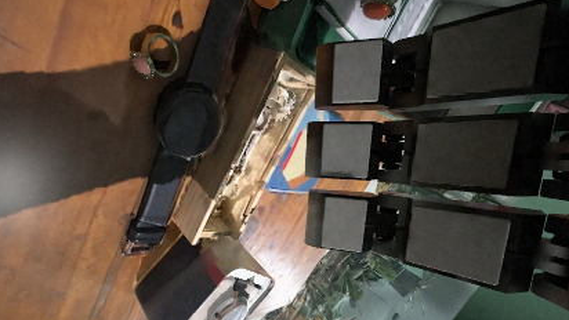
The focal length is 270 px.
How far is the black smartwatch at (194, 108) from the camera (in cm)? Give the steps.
Actual size ≈ 4.0 cm
Edge pixels: (167, 98), (222, 120)
Size in pixels = √((222 - 167)² + (120 - 98)²) = 59 px
Distance from the camera = focal length × actual size / size in pixels = 270 × 4.0 / 59 = 18.3 cm
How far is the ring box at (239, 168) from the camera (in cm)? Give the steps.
Actual size ≈ 14.8 cm
Edge pixels: (210, 237), (288, 57)
Size in pixels = √((288 - 210)² + (237 - 57)²) = 196 px
Distance from the camera = focal length × actual size / size in pixels = 270 × 14.8 / 196 = 20.4 cm
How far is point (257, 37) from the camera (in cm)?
18.8
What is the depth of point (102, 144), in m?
0.160
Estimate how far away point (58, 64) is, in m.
0.128
